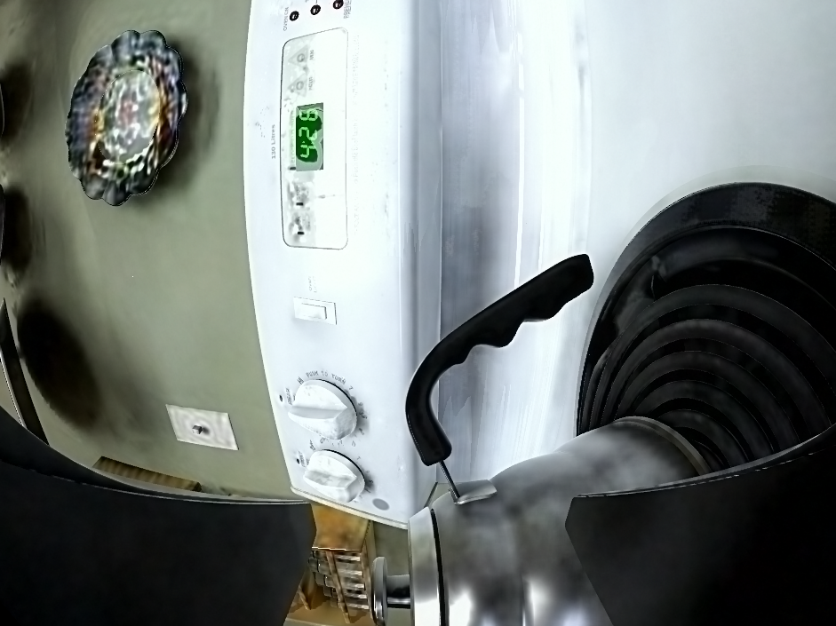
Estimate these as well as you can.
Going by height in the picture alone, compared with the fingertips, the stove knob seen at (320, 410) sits higher.
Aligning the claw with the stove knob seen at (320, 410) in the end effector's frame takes 0.080 m to the left and 0.066 m down.
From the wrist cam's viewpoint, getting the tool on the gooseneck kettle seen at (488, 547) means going down.
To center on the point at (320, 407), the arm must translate left.
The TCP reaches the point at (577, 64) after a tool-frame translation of 0.100 m to the right, 0.181 m up and 0.158 m forward.
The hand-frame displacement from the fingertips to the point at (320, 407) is 0.081 m to the left, 0.065 m down and 0.173 m forward.
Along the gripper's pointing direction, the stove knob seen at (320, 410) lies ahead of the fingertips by 0.169 m.
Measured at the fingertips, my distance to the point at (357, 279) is 0.174 m.
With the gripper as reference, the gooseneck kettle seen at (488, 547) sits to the right.
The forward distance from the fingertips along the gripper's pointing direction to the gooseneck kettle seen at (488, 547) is 0.015 m.
